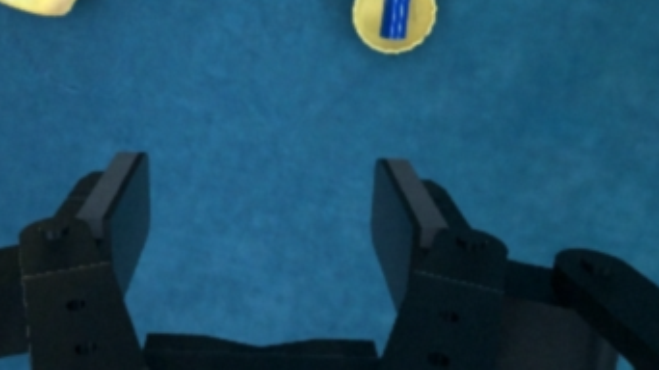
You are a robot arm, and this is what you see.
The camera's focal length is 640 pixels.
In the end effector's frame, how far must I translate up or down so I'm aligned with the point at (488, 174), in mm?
Go 97 mm down.
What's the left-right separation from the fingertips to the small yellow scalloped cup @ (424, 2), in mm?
About 94 mm to the right.
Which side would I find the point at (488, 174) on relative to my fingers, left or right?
It's right for the point at (488, 174).
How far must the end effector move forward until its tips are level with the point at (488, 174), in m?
Estimated 0.243 m.
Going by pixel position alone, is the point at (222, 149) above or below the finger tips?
In the image, the point at (222, 149) is above the finger tips.
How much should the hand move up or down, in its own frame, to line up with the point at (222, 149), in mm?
Go 83 mm down.
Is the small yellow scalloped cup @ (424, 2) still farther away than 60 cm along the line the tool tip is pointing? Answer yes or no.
no
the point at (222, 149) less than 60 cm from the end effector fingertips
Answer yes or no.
yes
